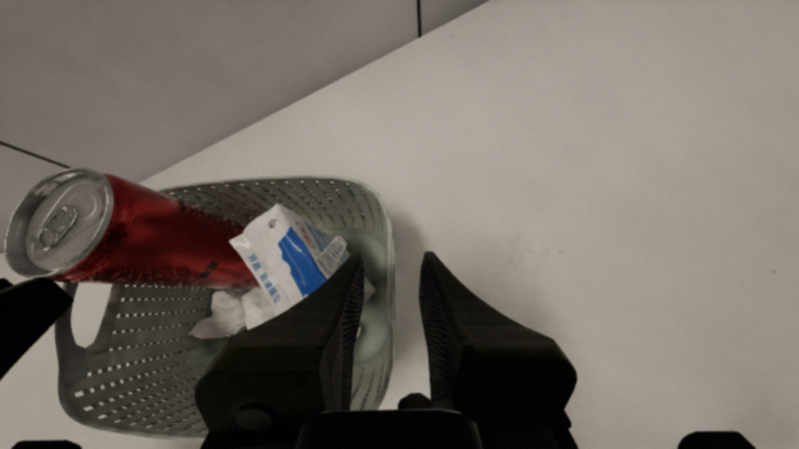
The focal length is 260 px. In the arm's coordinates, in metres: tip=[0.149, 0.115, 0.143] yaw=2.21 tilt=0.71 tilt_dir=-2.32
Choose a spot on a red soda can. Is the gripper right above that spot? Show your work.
Red soda can: pixel (91, 235)
Going straight down, the gripper lands at: (412, 281)
Error right in the image ~ -0.138 m
Error up in the image ~ 0.014 m
Image right, in the arm's axes = (cos(yaw), sin(yaw)) = (cos(2.21), sin(2.21)) = (-0.597, 0.803)
Image up, in the arm's axes = (-sin(yaw), cos(yaw)) = (-0.803, -0.597)
Move = error right * image right + error up * image up = -0.138 * (-0.597, 0.803) + 0.014 * (-0.803, -0.597) = (0.071, -0.119) m
New position = tip + move = (0.149, 0.115) + (0.071, -0.119) = (0.220, -0.004) m
Distance to move = sqrt(0.071**2 + (-0.119)**2) = 0.139 m
Lined up (within 0.02 m)? 0.139 >= 0.02, so no
